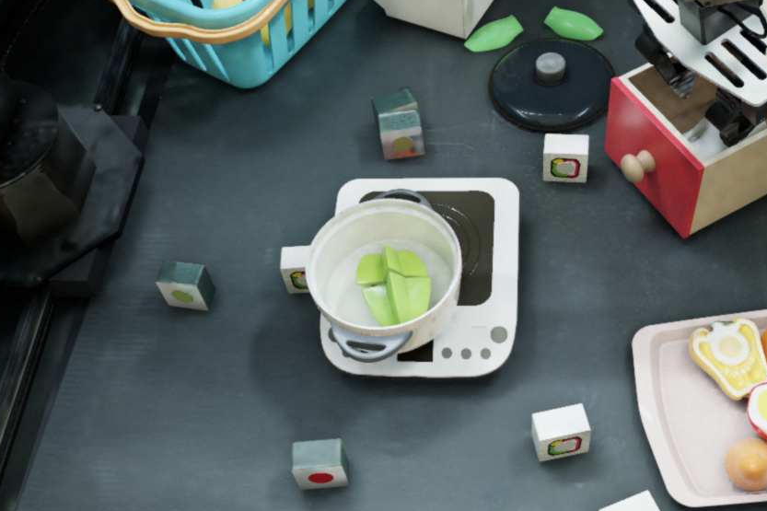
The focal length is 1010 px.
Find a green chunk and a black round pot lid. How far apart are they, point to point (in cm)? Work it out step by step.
Green chunk: pixel (389, 295), depth ≈ 75.2 cm
Black round pot lid: pixel (563, 89), depth ≈ 91.9 cm
Offset across the image ≈ 24.4 cm
Depth offset = 91.9 − 75.2 = 16.7 cm
Distance = √(offset across the image² + depth offset²) = √(24.4² + 16.7²) = 29.6 cm
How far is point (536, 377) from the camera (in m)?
0.779
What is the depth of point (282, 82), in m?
0.990
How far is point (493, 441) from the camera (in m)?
0.755
